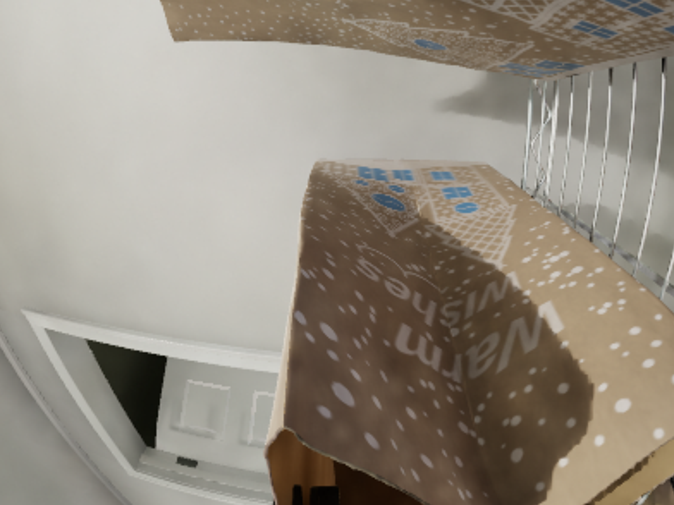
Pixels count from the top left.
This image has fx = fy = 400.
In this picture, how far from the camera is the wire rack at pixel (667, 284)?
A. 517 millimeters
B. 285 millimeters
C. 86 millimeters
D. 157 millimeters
D
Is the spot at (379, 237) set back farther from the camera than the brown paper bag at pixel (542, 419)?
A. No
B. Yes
B
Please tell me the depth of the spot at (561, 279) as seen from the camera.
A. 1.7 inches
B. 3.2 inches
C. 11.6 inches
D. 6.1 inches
D
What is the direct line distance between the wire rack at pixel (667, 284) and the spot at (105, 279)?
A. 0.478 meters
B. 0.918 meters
B
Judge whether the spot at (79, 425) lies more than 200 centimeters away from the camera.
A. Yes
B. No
B
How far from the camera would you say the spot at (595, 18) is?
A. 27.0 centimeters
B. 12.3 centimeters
B
